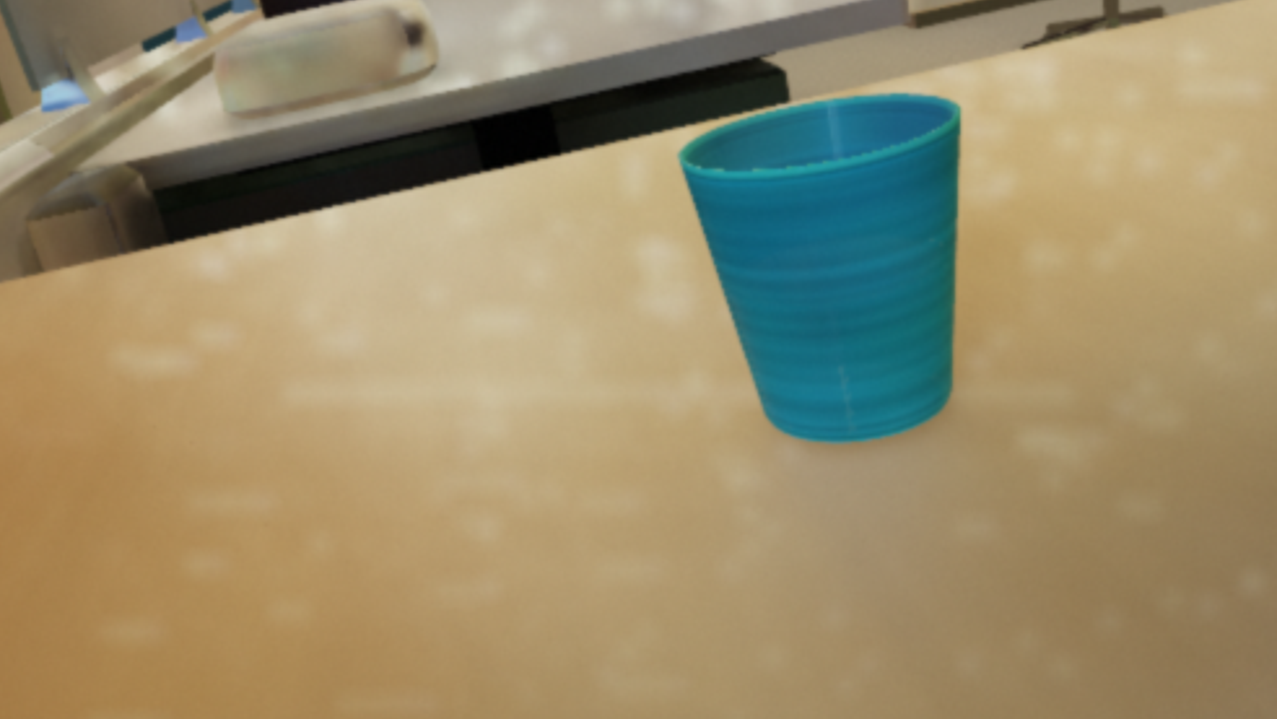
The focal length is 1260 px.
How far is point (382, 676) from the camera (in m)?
0.288
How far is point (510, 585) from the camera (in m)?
0.314
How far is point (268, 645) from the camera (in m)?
0.311
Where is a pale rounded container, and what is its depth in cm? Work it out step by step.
Position in the image: (258, 81)
Edge pixels: (215, 79), (435, 30)
Apparent span = sqrt((435 - 215)**2 + (79 - 30)**2) = 225 px
Real span ~ 20.7 cm
Distance from the camera = focal length * real span / apparent span = 1260 * 20.7 / 225 = 115.9 cm
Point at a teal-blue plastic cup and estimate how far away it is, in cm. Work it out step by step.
Position in the image: (839, 177)
Edge pixels: (724, 294), (957, 247)
Apparent span = sqrt((957 - 724)**2 + (294 - 247)**2) = 238 px
Real span ~ 6.4 cm
Distance from the camera = focal length * real span / apparent span = 1260 * 6.4 / 238 = 33.9 cm
